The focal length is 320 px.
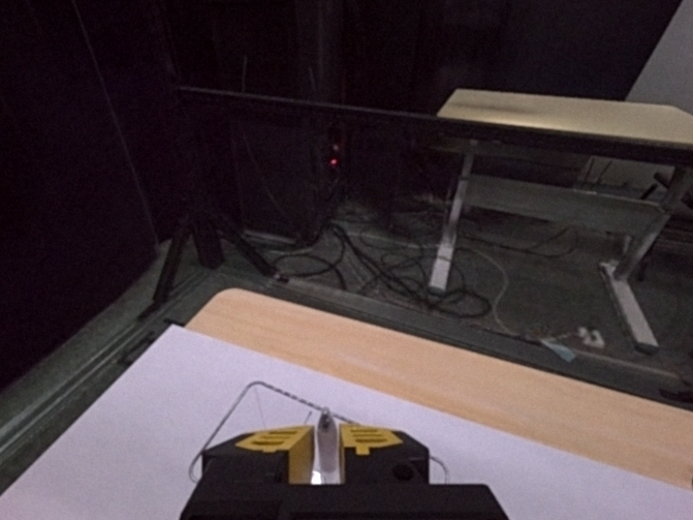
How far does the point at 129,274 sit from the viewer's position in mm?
1343

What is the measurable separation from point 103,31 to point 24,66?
0.39m

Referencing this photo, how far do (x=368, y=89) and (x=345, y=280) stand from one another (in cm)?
103.8

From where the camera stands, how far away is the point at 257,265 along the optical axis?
1.39 metres

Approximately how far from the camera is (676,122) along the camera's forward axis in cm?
98.7

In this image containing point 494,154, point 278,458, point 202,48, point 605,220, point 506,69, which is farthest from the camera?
point 494,154

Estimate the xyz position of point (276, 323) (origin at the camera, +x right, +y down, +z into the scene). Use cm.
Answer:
(-9.0, 8.0, 41.0)

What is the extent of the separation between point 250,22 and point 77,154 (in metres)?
0.74

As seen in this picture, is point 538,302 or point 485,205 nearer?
point 538,302

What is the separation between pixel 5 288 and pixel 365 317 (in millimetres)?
1132

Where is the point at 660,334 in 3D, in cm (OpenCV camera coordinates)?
(120.3, 28.3, 124.0)

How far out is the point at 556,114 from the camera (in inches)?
41.21

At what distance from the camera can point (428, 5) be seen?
155.0cm

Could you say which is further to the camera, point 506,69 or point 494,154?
point 494,154

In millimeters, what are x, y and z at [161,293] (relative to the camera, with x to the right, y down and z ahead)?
(-712, 125, 1227)

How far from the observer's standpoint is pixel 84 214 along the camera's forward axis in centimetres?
111.0

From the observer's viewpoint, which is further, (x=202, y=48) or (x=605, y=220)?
(x=605, y=220)

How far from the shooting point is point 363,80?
5.545 feet

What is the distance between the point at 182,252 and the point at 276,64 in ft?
2.64

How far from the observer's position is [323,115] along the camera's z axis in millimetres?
900

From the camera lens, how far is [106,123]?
114.2 cm

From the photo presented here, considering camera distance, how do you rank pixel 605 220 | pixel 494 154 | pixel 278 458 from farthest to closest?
pixel 494 154
pixel 605 220
pixel 278 458

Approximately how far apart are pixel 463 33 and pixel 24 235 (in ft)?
6.55
